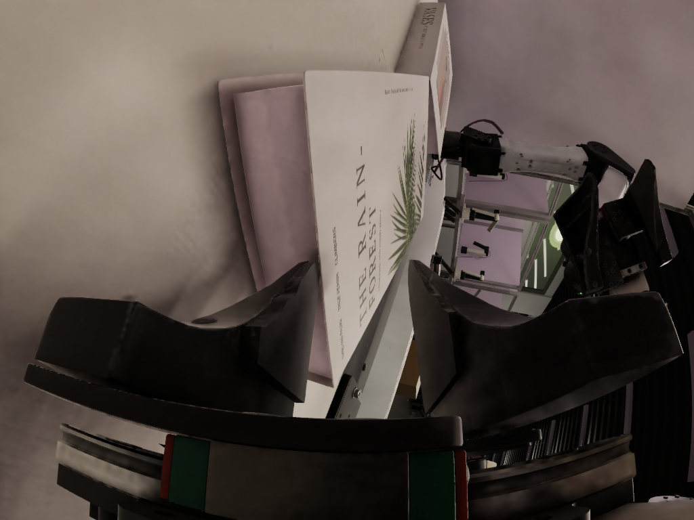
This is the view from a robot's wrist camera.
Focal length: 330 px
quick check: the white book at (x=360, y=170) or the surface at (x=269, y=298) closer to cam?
The surface at (x=269, y=298) is closest.
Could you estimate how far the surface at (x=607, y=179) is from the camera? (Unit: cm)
46.3 centimeters from the camera.
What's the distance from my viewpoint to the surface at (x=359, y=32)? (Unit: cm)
It's about 23.1 centimeters away.
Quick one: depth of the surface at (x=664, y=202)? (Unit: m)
Somewhere near 0.728 meters.
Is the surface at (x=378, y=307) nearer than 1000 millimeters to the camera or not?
yes
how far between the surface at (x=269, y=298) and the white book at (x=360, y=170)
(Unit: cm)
About 10.0 centimeters apart.
